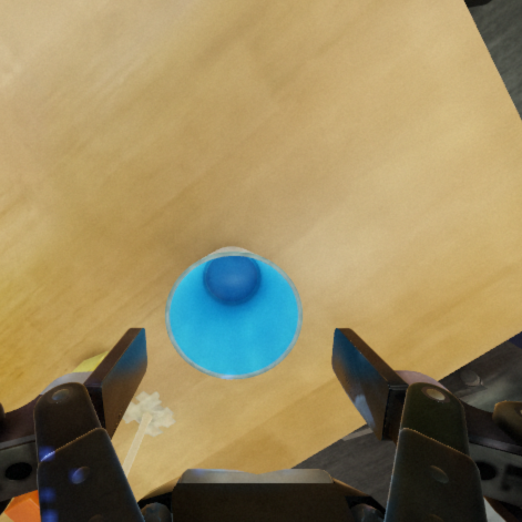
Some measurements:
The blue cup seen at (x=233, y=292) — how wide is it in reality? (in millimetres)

77 millimeters, roughly.

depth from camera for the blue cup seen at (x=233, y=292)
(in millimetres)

Around 217 millimeters.

